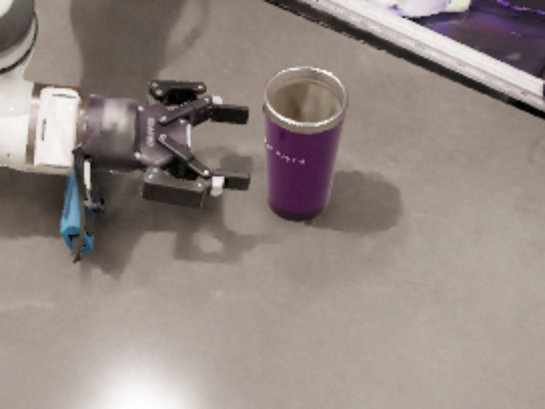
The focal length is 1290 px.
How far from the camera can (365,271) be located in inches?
52.07

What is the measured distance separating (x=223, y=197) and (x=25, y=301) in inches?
9.18

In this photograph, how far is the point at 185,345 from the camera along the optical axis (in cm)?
125.8

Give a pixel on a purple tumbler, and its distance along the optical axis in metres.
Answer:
(291, 157), 1.276 metres

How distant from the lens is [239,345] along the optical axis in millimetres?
1260

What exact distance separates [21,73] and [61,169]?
4.08 inches

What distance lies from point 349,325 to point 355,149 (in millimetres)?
238

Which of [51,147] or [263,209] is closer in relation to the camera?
[51,147]

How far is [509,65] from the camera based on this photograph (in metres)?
1.64

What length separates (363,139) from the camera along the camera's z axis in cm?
144.3

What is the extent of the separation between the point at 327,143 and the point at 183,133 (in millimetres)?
146

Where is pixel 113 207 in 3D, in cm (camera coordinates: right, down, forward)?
(-16.5, 0.3, 136.5)

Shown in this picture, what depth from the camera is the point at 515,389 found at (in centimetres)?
123.6

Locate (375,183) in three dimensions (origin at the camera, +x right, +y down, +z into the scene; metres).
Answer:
(0.112, -0.023, 1.401)

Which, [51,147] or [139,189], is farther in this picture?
[139,189]

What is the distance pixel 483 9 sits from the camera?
5.593 feet

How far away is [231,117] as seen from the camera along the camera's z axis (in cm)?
134.0
